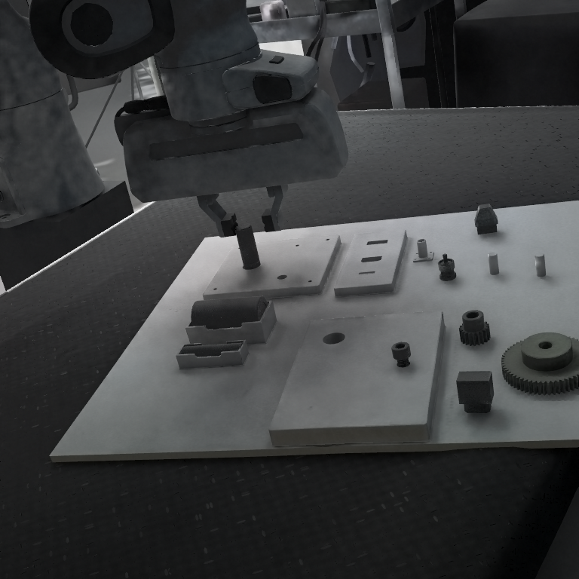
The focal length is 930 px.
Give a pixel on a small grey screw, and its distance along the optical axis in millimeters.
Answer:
[399,348], 659 millimeters

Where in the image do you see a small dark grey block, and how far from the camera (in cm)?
(484,226), 86.3 cm

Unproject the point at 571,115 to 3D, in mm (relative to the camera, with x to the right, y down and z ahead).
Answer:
(346, -214, 1149)

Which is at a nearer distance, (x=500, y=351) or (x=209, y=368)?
(x=500, y=351)

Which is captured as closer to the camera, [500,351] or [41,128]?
[500,351]

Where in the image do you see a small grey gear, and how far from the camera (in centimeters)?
[476,334], 68.7 centimeters

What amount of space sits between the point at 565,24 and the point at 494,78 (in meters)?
0.194

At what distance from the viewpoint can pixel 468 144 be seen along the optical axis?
1127 mm

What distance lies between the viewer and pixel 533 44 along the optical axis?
190.1 cm

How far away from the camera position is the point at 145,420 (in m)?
0.686

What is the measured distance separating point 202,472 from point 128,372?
16.1 cm

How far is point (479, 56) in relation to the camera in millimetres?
1984

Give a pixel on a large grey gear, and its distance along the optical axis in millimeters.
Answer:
(556, 360), 619 millimeters

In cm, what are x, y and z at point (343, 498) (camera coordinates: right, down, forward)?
(3.3, 12.8, 57.2)

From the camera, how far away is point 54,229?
3.885 feet

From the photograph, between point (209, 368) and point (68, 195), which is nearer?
point (209, 368)

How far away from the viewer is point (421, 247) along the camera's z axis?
2.748 ft

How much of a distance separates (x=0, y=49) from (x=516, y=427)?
812 mm

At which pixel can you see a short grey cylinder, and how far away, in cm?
(244, 229), 86.0 cm

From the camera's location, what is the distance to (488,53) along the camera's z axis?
6.472 feet

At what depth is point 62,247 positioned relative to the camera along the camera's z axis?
119.3 centimetres

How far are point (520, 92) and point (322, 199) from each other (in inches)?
41.52

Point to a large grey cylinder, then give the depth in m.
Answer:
(207,310), 0.763 m
